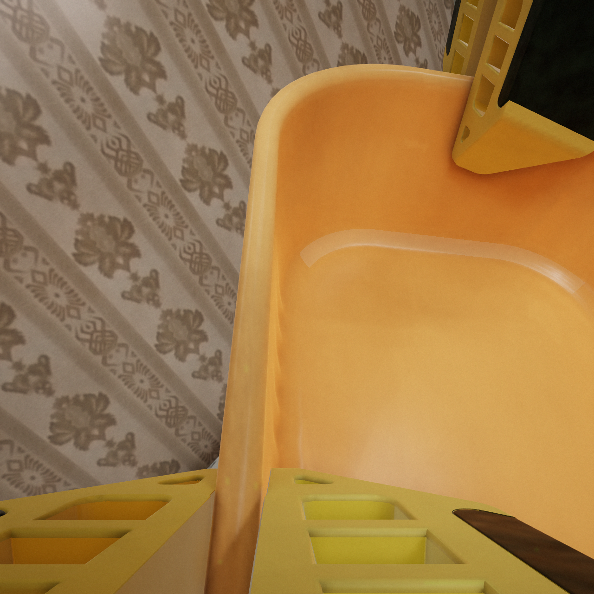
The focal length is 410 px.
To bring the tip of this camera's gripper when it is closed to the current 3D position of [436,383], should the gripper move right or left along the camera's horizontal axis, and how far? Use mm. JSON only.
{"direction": "right", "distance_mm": 55}

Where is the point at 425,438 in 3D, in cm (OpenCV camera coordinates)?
(4.0, 4.4, 12.8)

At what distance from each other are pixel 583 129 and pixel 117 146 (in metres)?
0.421

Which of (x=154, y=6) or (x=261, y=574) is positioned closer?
(x=261, y=574)

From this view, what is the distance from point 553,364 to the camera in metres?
0.153

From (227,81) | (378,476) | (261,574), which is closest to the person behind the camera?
(261,574)

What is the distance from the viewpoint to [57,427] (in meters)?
0.435

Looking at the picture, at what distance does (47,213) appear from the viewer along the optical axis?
0.399m

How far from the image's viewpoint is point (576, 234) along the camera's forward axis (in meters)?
0.172

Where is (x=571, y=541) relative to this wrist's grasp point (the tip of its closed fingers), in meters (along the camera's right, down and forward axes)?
(0.084, 0.033, 0.044)

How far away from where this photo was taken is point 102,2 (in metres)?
0.397

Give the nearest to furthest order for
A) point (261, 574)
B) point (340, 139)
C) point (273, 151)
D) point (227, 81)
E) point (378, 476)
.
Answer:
point (261, 574)
point (273, 151)
point (378, 476)
point (340, 139)
point (227, 81)

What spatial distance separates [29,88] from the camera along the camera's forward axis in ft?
1.230

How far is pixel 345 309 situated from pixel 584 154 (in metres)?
0.089

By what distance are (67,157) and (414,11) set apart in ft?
1.858

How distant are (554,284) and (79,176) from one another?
1.368 feet

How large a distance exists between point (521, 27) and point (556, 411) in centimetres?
11.8

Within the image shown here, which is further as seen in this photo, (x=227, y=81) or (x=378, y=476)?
(x=227, y=81)

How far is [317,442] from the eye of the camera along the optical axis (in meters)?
0.122

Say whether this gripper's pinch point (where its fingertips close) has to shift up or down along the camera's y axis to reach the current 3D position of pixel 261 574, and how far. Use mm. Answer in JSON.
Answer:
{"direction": "up", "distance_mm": 17}

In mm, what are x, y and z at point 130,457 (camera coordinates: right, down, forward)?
(-197, 190, 488)

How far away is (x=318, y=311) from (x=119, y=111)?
383mm

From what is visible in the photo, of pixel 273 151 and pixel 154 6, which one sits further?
pixel 154 6

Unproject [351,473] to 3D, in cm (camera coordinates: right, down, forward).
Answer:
(1.6, 5.1, 11.8)

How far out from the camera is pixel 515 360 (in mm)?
151

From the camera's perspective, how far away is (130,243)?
44.8cm

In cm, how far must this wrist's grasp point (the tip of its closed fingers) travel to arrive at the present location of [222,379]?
48.8
